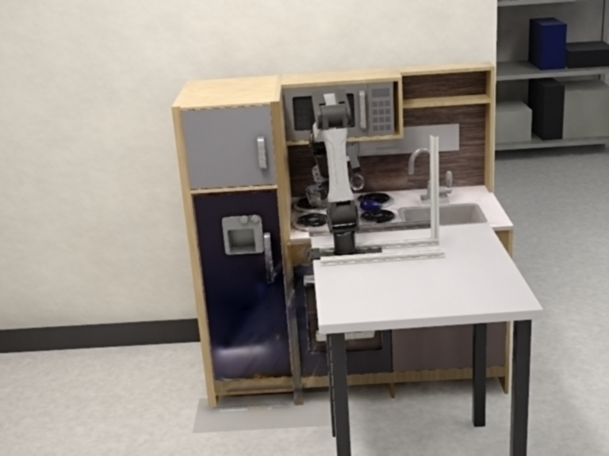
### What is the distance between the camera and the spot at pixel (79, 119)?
Approx. 9.6 feet.

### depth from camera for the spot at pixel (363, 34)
Approx. 9.3 feet.

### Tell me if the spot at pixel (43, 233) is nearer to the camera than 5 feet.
Nope.

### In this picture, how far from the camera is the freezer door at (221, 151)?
Approx. 8.2 feet.

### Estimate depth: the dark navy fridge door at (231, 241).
Approx. 8.7 feet.

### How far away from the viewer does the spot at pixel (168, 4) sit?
Approx. 9.2 feet.

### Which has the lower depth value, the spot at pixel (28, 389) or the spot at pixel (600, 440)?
The spot at pixel (600, 440).

